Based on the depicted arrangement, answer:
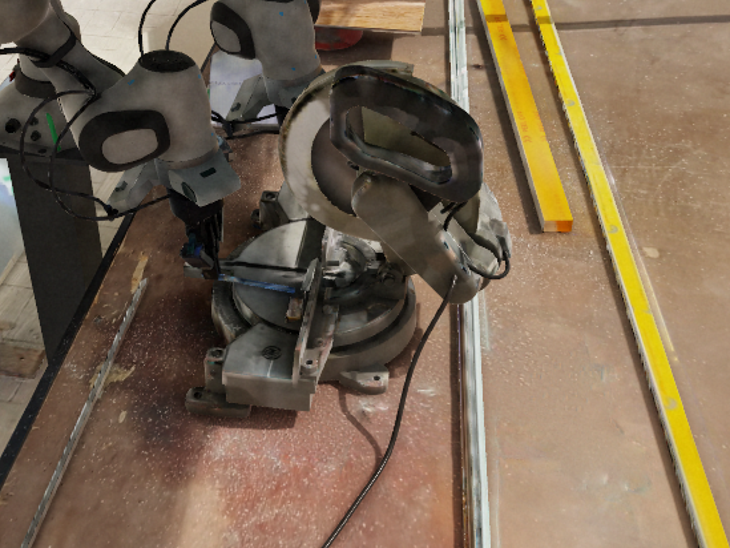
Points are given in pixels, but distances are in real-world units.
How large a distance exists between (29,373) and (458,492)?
1590 millimetres

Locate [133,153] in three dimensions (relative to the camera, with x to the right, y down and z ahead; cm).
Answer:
(-29.2, -15.2, 141.7)

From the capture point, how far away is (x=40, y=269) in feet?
7.329

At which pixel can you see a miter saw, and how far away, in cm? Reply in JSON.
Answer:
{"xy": [386, 142], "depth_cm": 149.8}

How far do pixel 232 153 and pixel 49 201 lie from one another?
0.376m

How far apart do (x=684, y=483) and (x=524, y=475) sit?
0.682 ft

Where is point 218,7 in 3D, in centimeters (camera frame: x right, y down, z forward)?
(-21.6, -39.3, 164.7)

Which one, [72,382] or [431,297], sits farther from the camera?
[431,297]

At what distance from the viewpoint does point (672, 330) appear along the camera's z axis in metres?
1.729

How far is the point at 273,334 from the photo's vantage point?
157.6 cm

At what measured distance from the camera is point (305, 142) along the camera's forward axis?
59.37 inches

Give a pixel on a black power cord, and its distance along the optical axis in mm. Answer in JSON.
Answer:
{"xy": [439, 310], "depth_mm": 1505}

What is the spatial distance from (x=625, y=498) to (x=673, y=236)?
586mm

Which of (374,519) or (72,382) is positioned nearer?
(374,519)

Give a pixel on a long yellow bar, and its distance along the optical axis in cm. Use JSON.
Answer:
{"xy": [529, 140], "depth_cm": 207.0}

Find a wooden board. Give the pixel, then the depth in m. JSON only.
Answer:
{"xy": [338, 0], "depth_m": 2.359}

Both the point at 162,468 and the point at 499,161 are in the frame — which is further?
the point at 499,161

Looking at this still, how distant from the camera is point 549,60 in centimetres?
234.0

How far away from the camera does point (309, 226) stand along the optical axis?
69.35 inches

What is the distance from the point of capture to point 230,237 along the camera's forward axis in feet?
6.140

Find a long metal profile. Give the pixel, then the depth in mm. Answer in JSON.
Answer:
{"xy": [471, 486], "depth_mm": 1477}

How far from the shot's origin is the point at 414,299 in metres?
1.690
